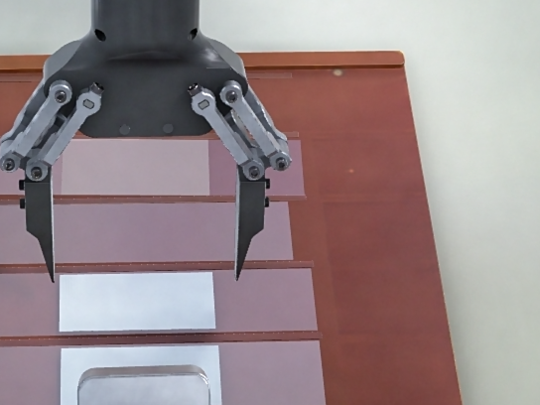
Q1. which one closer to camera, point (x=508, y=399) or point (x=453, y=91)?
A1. Point (x=508, y=399).

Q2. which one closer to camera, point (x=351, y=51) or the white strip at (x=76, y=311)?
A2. The white strip at (x=76, y=311).

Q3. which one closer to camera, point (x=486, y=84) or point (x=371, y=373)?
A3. Point (x=371, y=373).

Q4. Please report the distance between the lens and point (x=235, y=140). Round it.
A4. 0.81 m.

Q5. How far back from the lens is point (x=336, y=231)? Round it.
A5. 0.91 m.

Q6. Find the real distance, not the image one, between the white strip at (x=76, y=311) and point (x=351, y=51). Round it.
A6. 0.24 m.

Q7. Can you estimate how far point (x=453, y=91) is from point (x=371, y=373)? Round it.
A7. 0.22 m.

